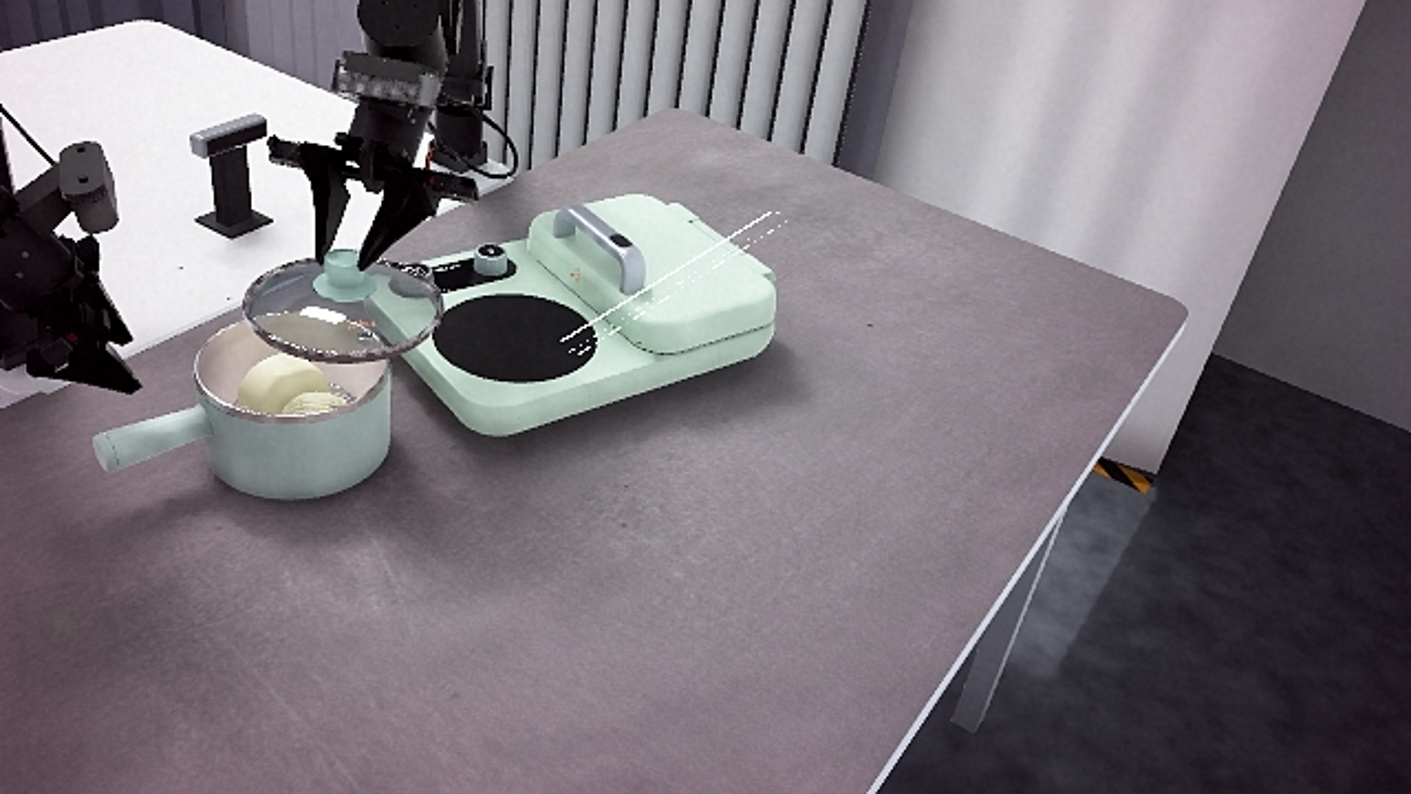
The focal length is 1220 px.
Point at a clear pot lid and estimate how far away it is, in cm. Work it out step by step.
Pixel: (340, 316)
Edges: (242, 306), (444, 306)
Span in pixels = 444 - 242 = 202 px
Actual span ≈ 15.7 cm
Depth = focal length * actual span / span in pixels = 1220 * 15.7 / 202 = 94.8 cm
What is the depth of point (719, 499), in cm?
108.2
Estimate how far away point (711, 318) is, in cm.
116.6
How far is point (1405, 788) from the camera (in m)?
1.920
